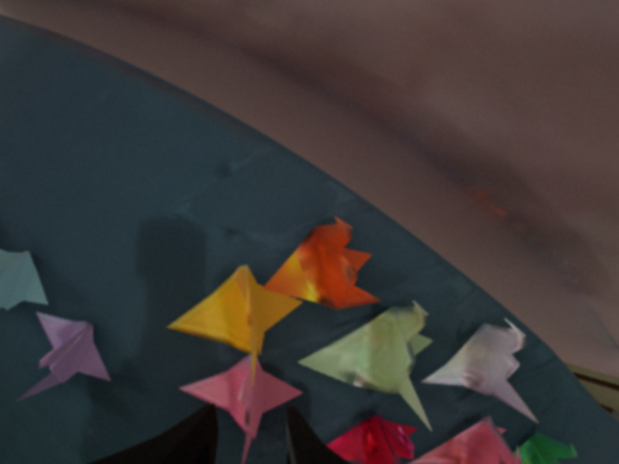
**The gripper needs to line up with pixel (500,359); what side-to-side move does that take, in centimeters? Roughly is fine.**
right: 11 centimeters

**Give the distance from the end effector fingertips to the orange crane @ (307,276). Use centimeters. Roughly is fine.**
6 centimeters

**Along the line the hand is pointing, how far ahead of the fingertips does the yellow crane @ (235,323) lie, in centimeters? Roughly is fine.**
3 centimeters

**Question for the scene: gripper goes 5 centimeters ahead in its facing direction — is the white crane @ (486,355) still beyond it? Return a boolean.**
false

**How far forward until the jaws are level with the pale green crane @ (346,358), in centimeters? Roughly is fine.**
3 centimeters

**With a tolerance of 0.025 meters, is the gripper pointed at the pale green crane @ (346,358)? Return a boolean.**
false

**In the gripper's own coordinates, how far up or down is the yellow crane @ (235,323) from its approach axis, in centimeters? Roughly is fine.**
up: 2 centimeters

